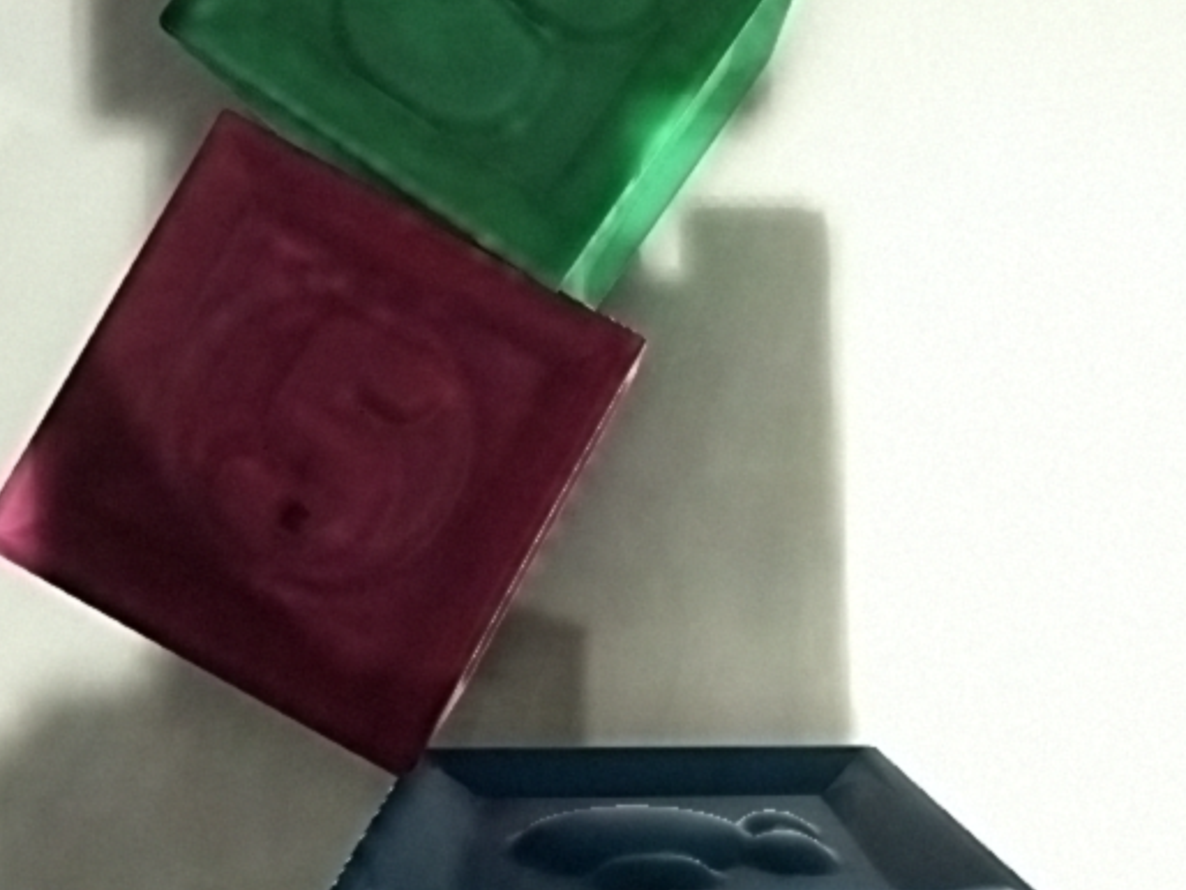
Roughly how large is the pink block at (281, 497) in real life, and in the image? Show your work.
Physical size ≈ 5.4 cm
Endpoints: (191, 661), (436, 221)
Apparent size = √((436 − 191)² + (661 − 221)²) = 504 px
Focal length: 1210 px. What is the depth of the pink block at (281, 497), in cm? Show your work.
Distance = focal length × physical size / apparent size = 1210 × 5.4 / 504 = 13.0 cm
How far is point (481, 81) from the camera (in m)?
0.14
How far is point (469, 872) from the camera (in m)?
0.11
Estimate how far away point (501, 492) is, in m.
0.13
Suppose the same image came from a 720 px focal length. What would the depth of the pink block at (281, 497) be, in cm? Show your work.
Distance = focal length × physical size / apparent size = 720 × 5.4 / 504 = 7.7 cm
